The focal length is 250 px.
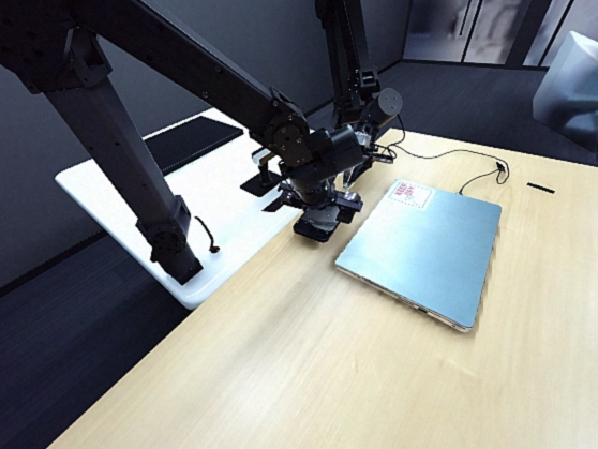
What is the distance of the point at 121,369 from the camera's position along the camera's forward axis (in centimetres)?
108.8

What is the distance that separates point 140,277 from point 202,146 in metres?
1.021

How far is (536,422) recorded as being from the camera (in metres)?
0.300

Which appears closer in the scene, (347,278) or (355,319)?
(355,319)

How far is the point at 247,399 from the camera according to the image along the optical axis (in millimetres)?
339

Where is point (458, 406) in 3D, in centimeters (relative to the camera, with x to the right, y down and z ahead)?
(19.9, 23.0, 31.6)

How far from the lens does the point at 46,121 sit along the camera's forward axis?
130.6 centimetres

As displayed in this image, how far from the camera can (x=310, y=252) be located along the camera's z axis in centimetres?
51.7

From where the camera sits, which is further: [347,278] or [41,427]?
[41,427]

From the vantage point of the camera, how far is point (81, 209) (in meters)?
1.574

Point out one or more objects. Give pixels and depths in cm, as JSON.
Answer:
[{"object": "laptop", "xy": [403, 256], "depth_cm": 46.3}]

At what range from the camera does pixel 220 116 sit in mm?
1084

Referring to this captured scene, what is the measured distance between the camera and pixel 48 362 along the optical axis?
1132 mm

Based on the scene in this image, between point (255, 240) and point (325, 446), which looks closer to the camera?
point (325, 446)

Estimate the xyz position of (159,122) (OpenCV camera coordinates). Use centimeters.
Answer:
(-98.4, -71.0, 174.0)

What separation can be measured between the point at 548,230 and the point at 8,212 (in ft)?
7.255

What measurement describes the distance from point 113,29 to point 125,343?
1362mm

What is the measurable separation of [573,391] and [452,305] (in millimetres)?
156
